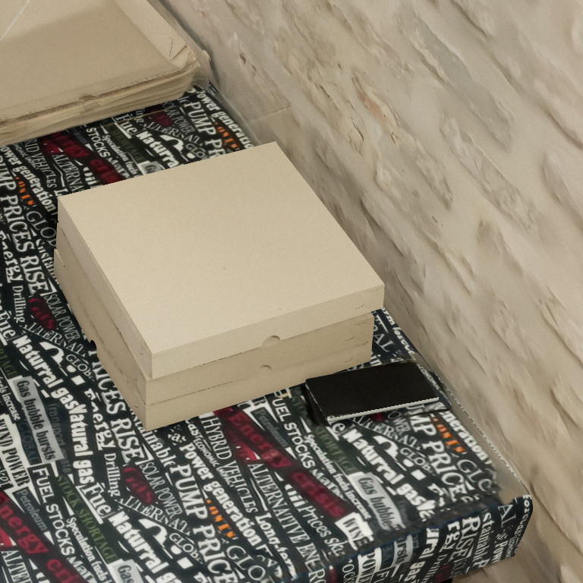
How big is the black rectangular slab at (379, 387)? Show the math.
Real span: about 15.9 cm
Edge pixels: (315, 400), (427, 379)
Span in pixels = sqrt((427 - 315)^2 + (400 - 379)^2) = 114 px
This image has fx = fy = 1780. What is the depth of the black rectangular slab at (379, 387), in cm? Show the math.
Distance = focal length * real span / span in pixels = 1780 * 15.9 / 114 = 248.3 cm
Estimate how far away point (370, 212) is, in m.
2.510
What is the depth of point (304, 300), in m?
2.336
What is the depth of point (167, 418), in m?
2.339
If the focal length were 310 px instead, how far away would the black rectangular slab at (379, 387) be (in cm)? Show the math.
Distance = focal length * real span / span in pixels = 310 * 15.9 / 114 = 43.2 cm
